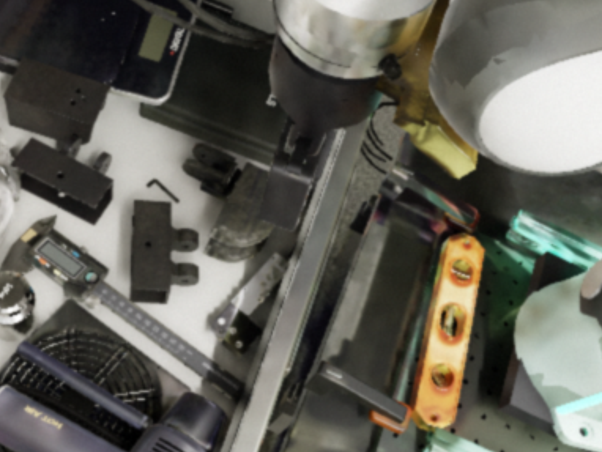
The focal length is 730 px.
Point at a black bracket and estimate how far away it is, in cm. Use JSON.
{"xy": [37, 159], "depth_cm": 59.6}
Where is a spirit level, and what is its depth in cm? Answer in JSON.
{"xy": [440, 413], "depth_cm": 65.6}
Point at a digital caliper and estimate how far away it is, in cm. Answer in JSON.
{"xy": [66, 265], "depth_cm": 58.9}
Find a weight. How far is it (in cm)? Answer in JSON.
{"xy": [7, 306], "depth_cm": 51.5}
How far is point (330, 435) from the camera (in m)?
0.65
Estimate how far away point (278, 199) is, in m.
0.48
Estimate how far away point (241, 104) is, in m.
0.68
